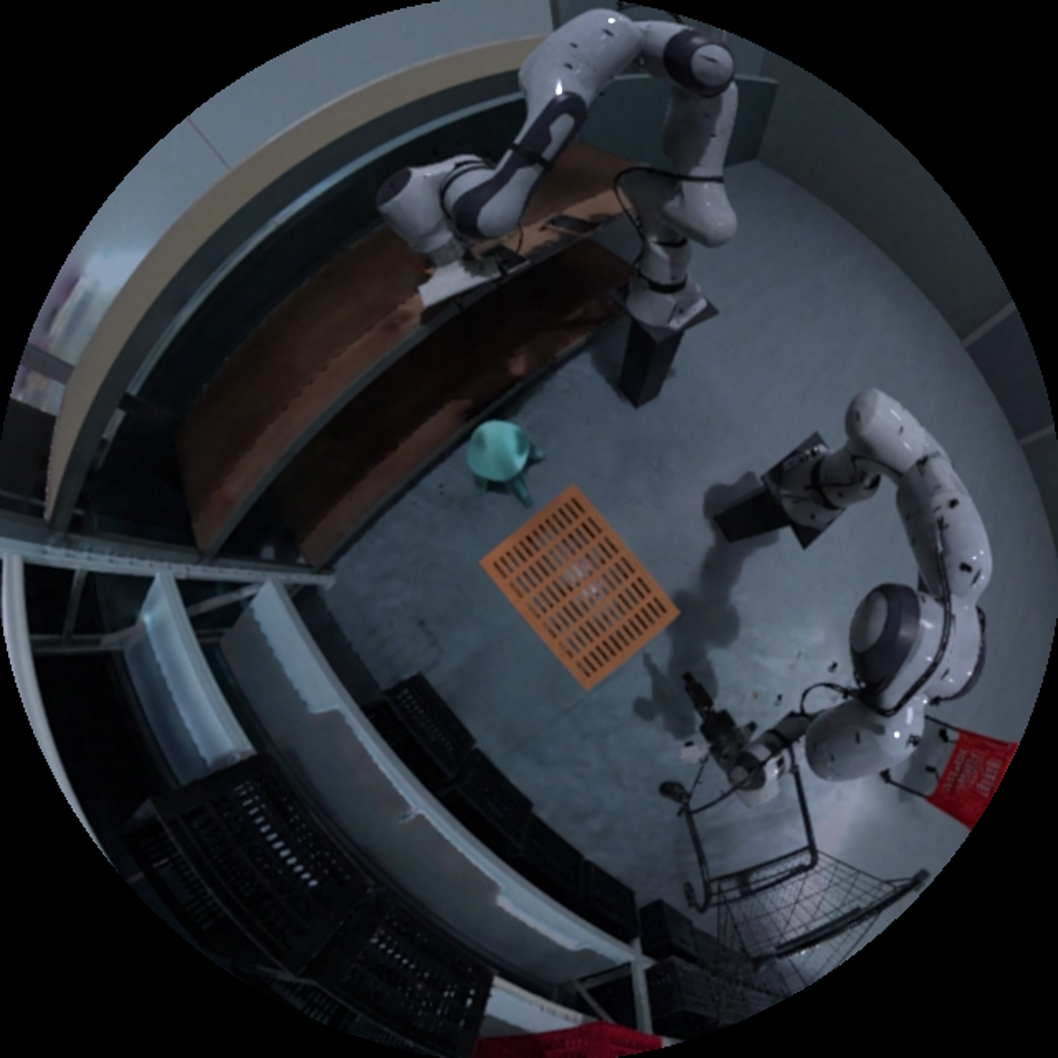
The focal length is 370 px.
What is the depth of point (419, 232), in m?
0.40
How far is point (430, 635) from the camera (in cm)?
127.1
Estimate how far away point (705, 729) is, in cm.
63.3
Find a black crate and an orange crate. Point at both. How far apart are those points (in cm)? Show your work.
Black crate: at (382, 908), depth ~ 36.4 cm
Orange crate: at (490, 566), depth ~ 100.0 cm
Difference across the image ~ 58.8 cm
Depth difference = 100.0 - 36.4 = 63.6 cm
Total distance = sqrt(difference across the image**2 + depth difference**2) = sqrt(58.8**2 + 63.6**2) = 86.6 cm
